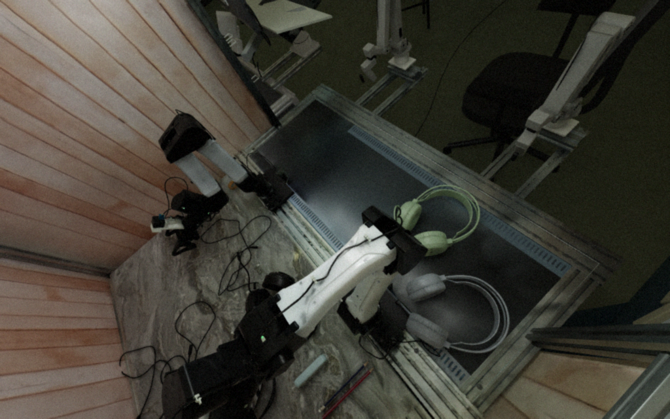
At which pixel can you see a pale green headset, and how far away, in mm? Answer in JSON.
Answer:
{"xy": [427, 239], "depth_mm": 675}

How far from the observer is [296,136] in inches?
44.89

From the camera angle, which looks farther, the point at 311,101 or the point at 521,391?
the point at 311,101

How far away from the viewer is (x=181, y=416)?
27.8 cm

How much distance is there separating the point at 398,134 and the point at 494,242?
505mm

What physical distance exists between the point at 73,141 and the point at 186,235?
0.467 meters

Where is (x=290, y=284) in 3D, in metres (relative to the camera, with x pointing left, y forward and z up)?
(0.133, 0.765, -0.226)

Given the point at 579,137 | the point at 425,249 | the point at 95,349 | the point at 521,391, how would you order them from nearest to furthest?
the point at 425,249
the point at 521,391
the point at 579,137
the point at 95,349

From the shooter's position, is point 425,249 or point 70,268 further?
point 70,268

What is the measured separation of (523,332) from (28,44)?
144.9 cm

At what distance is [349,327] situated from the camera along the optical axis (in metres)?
0.595

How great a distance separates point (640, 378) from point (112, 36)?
1256mm

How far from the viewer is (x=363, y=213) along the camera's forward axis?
392mm

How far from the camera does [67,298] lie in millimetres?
937

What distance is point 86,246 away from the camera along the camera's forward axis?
3.376 ft

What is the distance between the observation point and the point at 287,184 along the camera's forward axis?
1031 millimetres

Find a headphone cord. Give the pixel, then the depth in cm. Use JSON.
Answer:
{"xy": [137, 418], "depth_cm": 78.7}

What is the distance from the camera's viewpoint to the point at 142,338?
918mm

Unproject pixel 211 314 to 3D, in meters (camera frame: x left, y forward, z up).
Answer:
(0.427, 0.877, -0.364)
